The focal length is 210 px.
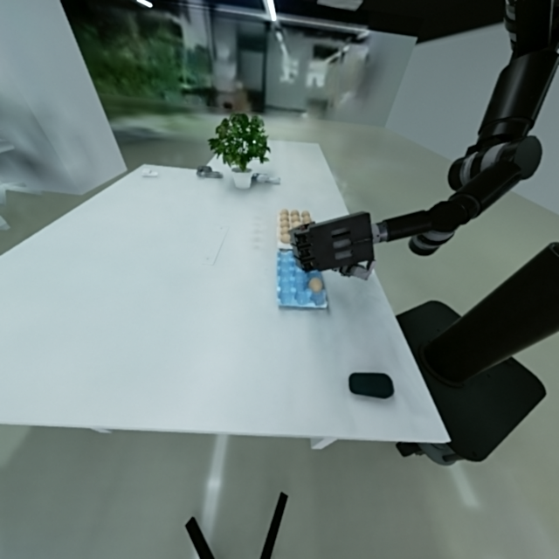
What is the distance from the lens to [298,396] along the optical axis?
1.446ft

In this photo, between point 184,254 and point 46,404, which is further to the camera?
point 184,254

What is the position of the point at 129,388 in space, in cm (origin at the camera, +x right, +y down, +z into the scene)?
(-30.6, 22.2, 42.2)

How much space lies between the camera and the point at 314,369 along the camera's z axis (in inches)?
19.11

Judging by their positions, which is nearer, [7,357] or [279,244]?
[7,357]

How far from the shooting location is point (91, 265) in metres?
0.654

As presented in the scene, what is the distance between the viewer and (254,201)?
3.579 feet

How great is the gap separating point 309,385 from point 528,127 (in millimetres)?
826

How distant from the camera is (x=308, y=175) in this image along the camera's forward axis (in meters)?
1.458

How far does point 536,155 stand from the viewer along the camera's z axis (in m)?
0.500

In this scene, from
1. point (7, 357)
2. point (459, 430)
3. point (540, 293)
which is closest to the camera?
point (7, 357)

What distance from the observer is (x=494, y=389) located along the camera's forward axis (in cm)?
83.1

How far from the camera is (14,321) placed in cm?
50.0

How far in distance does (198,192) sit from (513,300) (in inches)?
51.85

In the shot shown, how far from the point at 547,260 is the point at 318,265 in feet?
1.917

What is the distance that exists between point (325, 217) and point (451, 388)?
0.889 meters

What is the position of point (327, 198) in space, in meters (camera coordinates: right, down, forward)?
(0.282, -0.470, 1.204)
